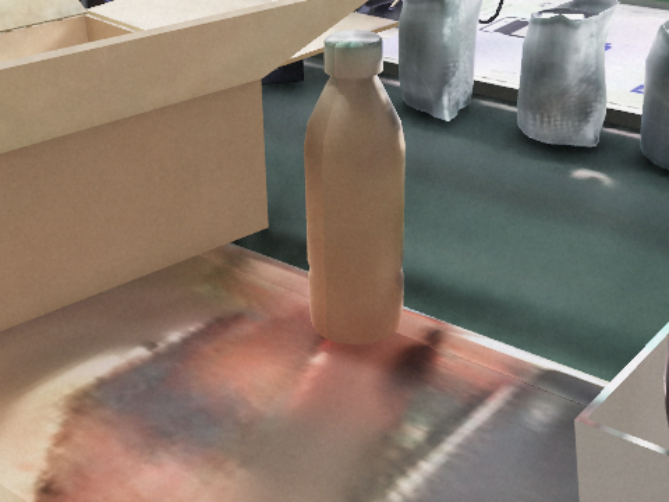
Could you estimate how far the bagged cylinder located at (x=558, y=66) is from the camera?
Its depth is about 42.7 inches.
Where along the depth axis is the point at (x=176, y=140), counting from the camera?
Around 32.4 inches.
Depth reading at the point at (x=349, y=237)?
27.7 inches, roughly.
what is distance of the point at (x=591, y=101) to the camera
About 43.3 inches.
